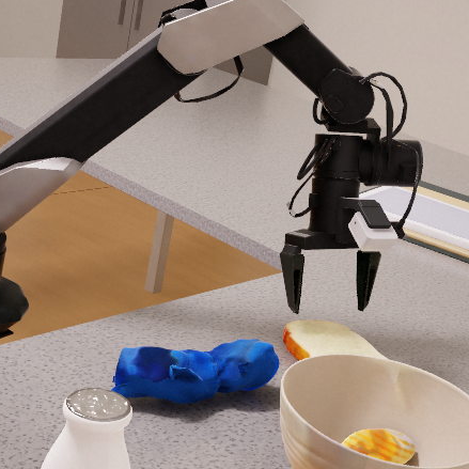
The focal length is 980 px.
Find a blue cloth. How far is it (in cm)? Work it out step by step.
Position in the image: (209, 374)
Endpoints: (193, 350), (197, 401)
Size in the image = sqrt((197 - 193)^2 + (401 - 350)^2) = 51 px
Actual size: about 5.1 cm
Distance = focal length * actual size / size in the image = 980 * 5.1 / 51 = 98.0 cm
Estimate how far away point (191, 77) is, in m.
1.073
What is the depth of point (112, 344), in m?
1.077
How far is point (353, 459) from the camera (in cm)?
78.0
